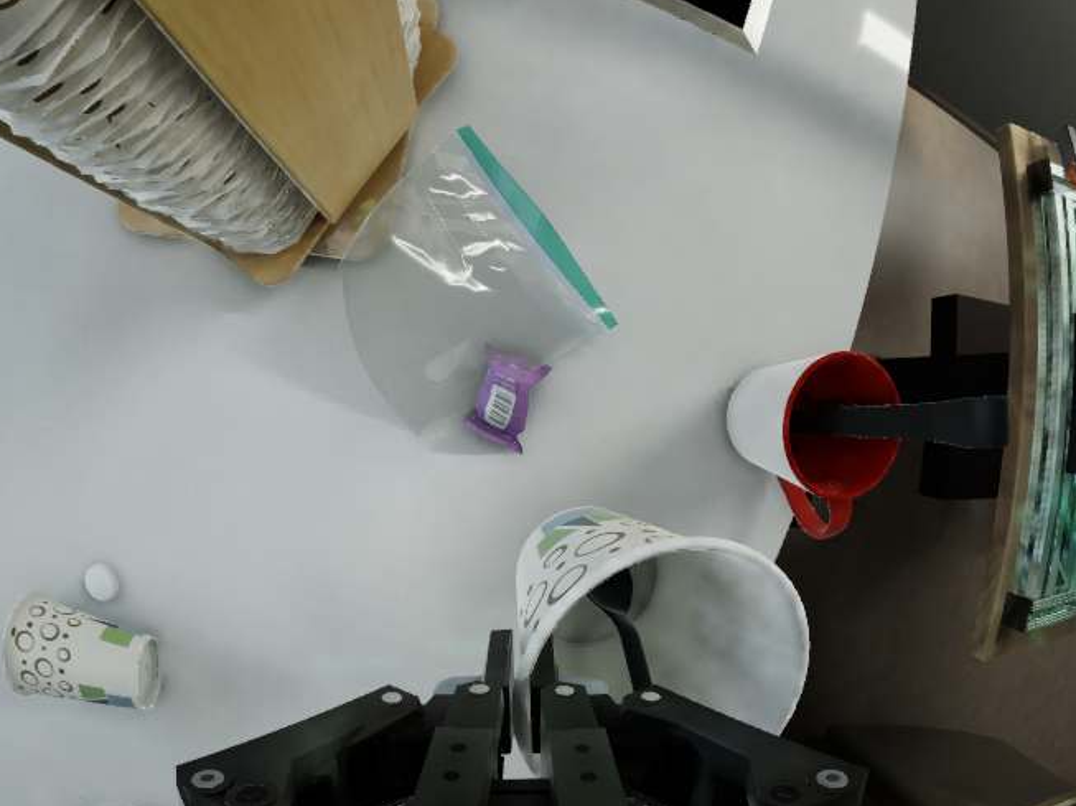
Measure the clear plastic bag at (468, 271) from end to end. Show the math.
True span ≈ 15.4 cm
Opposite edges: (354, 348), (546, 220)
Span in pixels = √((546 - 354)² + (348 - 220)²) = 231 px
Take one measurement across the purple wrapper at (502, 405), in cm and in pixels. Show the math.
True span ≈ 5.3 cm
Opposite edges: (491, 439), (517, 364)
Span in pixels = √((517 - 491)² + (439 - 364)²) = 79 px
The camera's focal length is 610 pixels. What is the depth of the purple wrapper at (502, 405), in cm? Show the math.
Depth = focal length × true span / span in pixels = 610 × 5.3 / 79 = 40.9 cm
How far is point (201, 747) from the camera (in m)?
0.387
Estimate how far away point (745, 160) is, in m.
0.436
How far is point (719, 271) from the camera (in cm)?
43.1
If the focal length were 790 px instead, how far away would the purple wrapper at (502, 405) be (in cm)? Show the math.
Depth = focal length × true span / span in pixels = 790 × 5.3 / 79 = 53.0 cm
